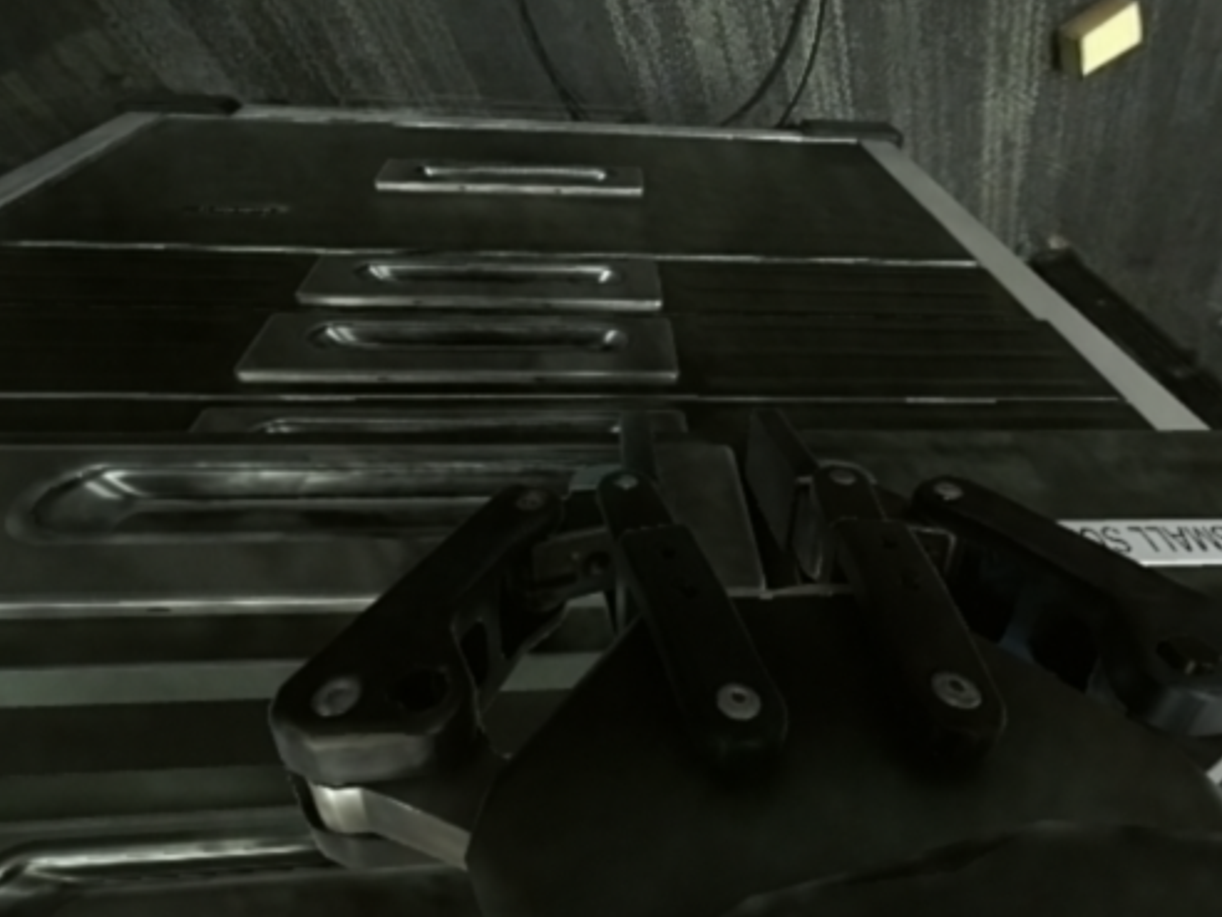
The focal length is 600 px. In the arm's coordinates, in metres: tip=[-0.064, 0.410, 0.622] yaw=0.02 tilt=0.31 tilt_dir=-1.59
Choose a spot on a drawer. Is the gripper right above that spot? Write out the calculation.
Drawer: at (733, 212)
Going straight down, the gripper lands at: (617, 14)
Gap right in the image: about 0.076 m
Gap up in the image: about -0.068 m
Image right, in the arm's axes = (cos(yaw), sin(yaw)) = (cos(0.02), sin(0.02)) = (1.000, 0.020)
Image up, in the arm's axes = (-sin(yaw), cos(yaw)) = (-0.020, 1.000)
Move = gap right * image right + gap up * image up = 0.076 * (1.000, 0.020) + (-0.068) * (-0.020, 1.000) = (0.077, -0.066) m
Goal = tip + move = (-0.064, 0.410) + (0.077, -0.066) = (0.013, 0.344) m
Distance to move = sqrt(0.077^2 + (-0.066)^2) = 0.101 m
Lined up (within 0.02 m)? 0.101 >= 0.02, so no
